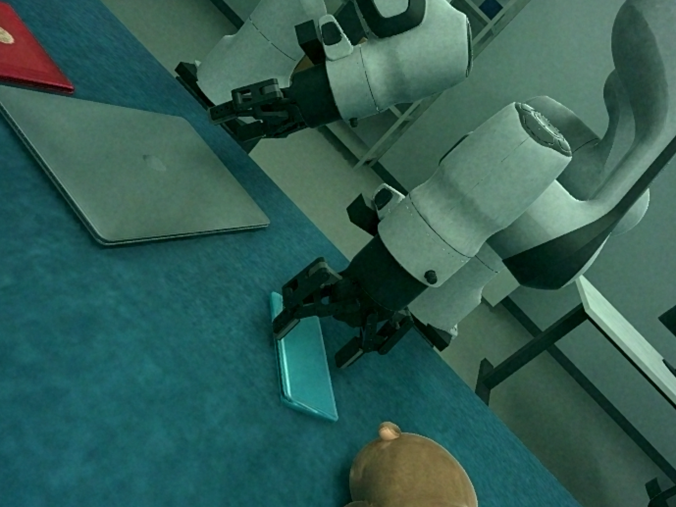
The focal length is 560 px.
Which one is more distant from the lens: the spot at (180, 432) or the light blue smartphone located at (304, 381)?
light blue smartphone located at (304, 381)
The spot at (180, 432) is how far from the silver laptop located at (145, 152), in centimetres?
37.0
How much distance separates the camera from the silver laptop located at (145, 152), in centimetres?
67.2
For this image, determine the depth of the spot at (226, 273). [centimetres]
64.1
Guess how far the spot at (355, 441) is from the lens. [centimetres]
58.9
